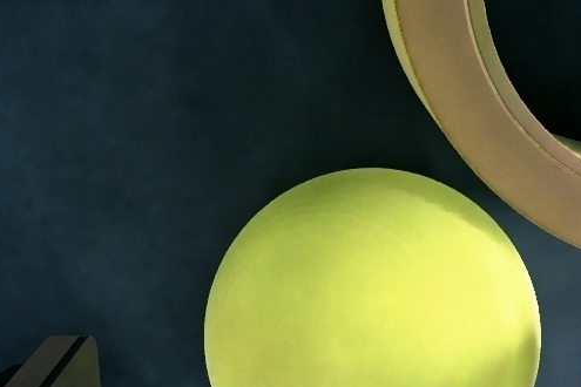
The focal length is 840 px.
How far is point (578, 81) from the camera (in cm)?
18.3
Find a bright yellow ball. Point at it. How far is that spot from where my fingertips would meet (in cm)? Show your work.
Where the fingertips would meet: at (346, 371), depth ≈ 15.1 cm
Bright yellow ball: at (384, 260), depth ≈ 13.6 cm
Forward = object depth − fingertip depth = 13.6 − 15.1 = -1.5 cm
Right of the fingertips ≈ 0.6 cm
Down from the fingertips ≈ -2.1 cm
Straight-line distance = √(forward² + right² + down²) = √((-1.5)² + 0.6² + (-2.1)²) = 2.6 cm
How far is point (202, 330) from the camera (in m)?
0.199
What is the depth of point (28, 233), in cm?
19.3
